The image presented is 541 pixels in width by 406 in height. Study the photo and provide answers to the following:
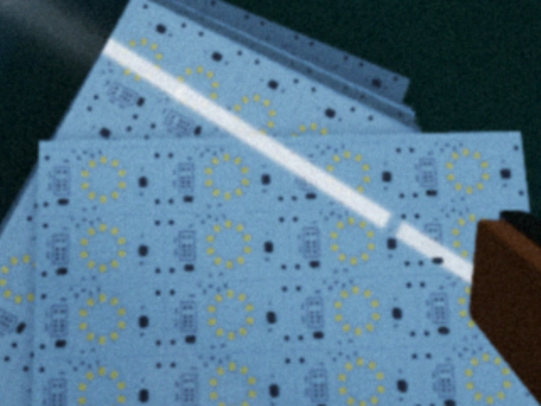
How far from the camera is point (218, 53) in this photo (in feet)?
0.822

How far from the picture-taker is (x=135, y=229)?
0.248 m

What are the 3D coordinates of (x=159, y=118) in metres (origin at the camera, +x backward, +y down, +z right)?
(-0.249, -0.043, -0.056)

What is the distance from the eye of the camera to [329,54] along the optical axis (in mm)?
303

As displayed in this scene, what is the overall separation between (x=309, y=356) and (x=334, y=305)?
0.084 ft

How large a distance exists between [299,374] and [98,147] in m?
0.142

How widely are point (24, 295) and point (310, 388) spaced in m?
0.140

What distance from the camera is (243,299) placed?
257mm

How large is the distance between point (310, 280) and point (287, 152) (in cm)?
6.1

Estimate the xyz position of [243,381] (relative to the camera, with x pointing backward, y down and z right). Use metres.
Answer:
(-0.259, 0.078, -0.015)

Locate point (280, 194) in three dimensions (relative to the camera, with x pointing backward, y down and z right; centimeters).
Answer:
(-25.7, -0.7, 0.3)

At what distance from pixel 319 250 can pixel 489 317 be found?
189mm

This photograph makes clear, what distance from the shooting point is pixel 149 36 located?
0.246m

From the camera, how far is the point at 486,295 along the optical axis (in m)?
0.073

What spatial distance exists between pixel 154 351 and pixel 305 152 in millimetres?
117

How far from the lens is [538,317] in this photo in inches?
2.44

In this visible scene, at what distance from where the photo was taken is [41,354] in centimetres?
24.4

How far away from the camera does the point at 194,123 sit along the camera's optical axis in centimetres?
25.2
